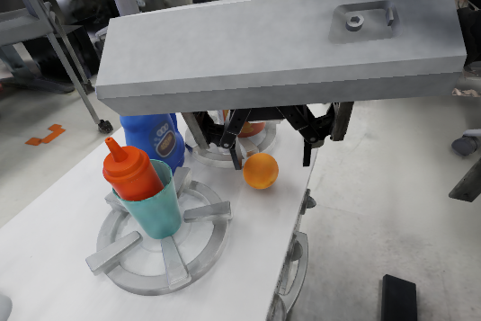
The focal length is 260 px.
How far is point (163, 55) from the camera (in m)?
0.10
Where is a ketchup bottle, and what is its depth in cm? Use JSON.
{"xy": [120, 172], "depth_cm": 18.4}
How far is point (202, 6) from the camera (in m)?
0.10
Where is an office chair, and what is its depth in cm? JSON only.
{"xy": [463, 147], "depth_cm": 93.1}
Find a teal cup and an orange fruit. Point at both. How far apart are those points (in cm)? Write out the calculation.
Teal cup: pixel (156, 216), depth ≈ 22.1 cm
Orange fruit: pixel (267, 169), depth ≈ 28.0 cm
Gap in the image plane ≈ 10.8 cm
Depth gap = 28.0 - 22.1 = 5.9 cm
Straight-line distance = sqrt(gap in the image plane^2 + depth gap^2) = sqrt(10.8^2 + 5.9^2) = 12.3 cm
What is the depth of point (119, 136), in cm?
39.5
